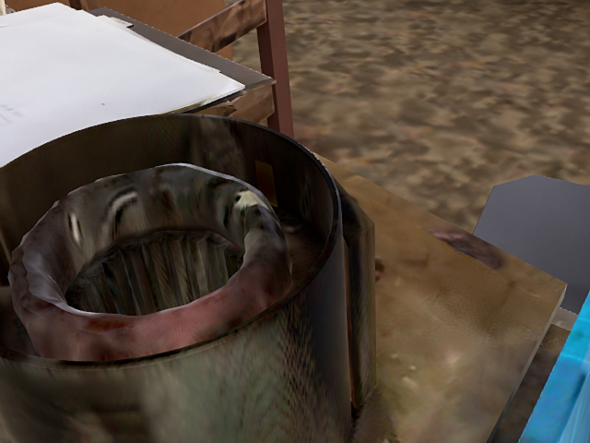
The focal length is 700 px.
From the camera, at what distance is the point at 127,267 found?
0.328 m

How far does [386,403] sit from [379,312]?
0.061 m

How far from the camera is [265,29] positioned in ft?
5.092

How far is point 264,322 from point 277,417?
0.051m

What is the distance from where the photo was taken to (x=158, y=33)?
0.560 m

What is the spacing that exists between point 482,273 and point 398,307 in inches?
2.27

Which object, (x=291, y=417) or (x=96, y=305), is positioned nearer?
(x=291, y=417)

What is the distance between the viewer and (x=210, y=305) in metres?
0.246

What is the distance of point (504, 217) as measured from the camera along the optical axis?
122.4 cm

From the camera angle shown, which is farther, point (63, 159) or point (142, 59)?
point (142, 59)

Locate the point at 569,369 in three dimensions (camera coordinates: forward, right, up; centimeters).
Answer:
(23.5, 9.4, -5.1)

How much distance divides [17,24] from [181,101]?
0.220 m

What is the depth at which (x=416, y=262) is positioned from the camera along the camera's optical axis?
42.2cm

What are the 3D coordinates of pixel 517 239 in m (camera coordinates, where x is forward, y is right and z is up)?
(1.178, 0.380, -0.031)

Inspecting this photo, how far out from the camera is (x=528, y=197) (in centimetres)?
126.0

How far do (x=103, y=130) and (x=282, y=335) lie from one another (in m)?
0.145

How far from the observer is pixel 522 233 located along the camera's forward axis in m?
1.190

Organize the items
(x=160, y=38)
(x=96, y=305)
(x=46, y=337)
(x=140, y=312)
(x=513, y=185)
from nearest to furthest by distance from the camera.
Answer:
(x=46, y=337) < (x=96, y=305) < (x=140, y=312) < (x=160, y=38) < (x=513, y=185)

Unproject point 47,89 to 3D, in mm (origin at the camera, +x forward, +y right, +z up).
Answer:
(453, -160, 85)

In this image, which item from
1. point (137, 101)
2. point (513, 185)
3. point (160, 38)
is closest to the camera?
point (137, 101)

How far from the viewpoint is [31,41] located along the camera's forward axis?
20.88 inches

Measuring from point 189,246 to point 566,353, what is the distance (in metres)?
0.173

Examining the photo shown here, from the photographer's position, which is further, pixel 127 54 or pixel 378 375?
pixel 127 54
